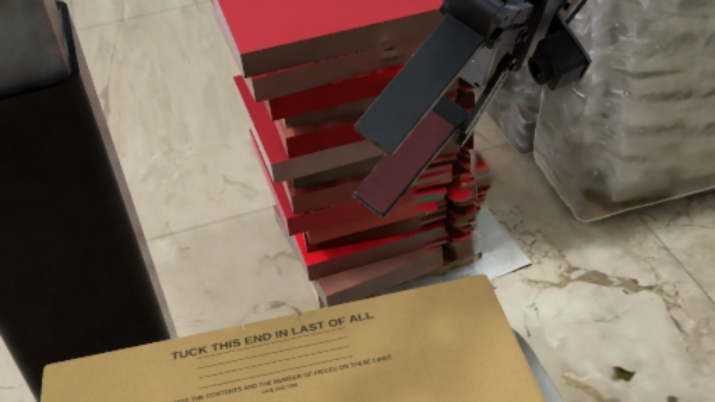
Estimate the distance from the camera to point (613, 235).
(A) 1.6 meters (B) 0.8 meters
A

Please tell me whether point (341, 123) or point (481, 138) is farther from the camera.
(A) point (481, 138) (B) point (341, 123)
A

Verify: point (671, 311) has smaller depth from the camera than point (457, 377).
(A) No (B) Yes
A

Of point (450, 401) and point (654, 219), which lies nearer to the camera?
(A) point (450, 401) (B) point (654, 219)
A

What's the distance between point (457, 377) and point (341, 123)?
(A) 0.9 meters (B) 0.4 meters
A

